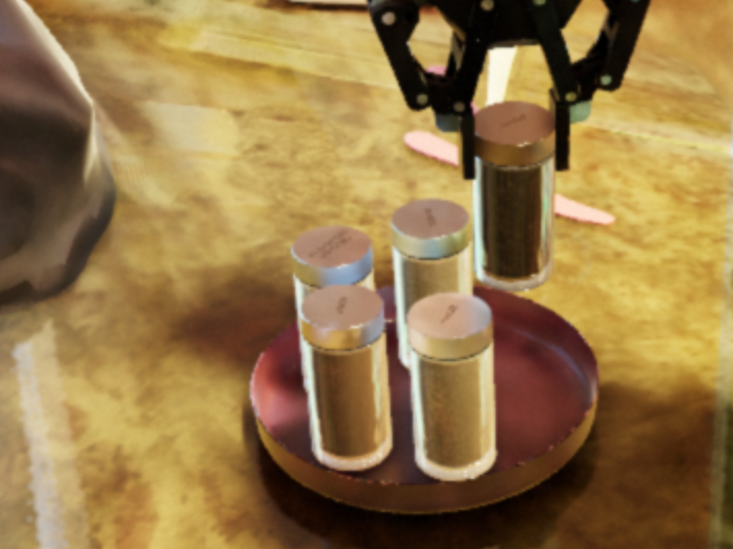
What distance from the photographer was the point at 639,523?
3.477 feet

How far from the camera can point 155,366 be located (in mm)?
1205

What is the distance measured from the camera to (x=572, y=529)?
1.059m

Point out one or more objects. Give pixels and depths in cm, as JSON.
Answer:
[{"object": "spice jar", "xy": [513, 248], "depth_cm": 107.2}]

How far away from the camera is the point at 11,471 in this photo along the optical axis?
3.702 ft

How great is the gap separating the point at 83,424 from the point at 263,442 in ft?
0.341

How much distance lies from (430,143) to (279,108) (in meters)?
0.126

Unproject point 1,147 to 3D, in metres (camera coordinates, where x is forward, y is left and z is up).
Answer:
(1.301, 0.226, 0.078)

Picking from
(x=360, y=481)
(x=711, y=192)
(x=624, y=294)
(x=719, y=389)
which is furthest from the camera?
(x=711, y=192)

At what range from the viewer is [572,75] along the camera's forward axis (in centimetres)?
102.9

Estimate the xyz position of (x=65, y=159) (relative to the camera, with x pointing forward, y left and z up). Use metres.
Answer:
(1.327, 0.190, 0.072)

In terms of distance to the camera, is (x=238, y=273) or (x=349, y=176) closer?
(x=238, y=273)

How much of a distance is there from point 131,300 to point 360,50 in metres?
0.350

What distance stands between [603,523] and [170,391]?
0.884 feet

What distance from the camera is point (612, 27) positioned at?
1.032m

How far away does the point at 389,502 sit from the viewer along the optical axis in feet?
3.506

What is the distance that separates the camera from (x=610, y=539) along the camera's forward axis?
105.0 cm

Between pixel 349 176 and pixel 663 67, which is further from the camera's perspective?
pixel 663 67
